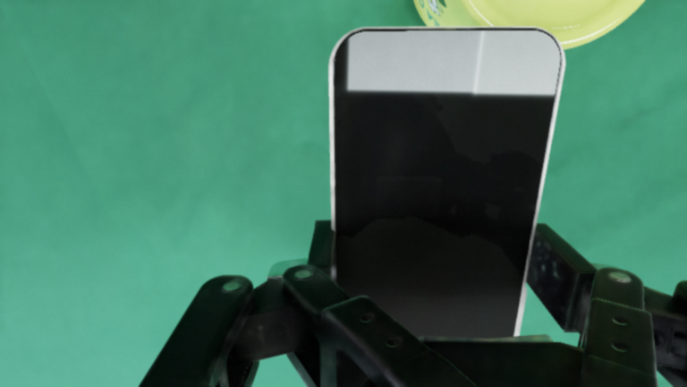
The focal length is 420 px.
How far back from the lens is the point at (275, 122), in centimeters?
26.8

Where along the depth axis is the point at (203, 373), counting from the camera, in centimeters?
8.1

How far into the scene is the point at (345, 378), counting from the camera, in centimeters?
9.5

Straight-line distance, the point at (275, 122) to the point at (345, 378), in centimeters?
19.9

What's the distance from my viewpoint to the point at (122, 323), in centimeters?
32.5

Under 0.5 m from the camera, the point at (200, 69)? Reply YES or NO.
YES

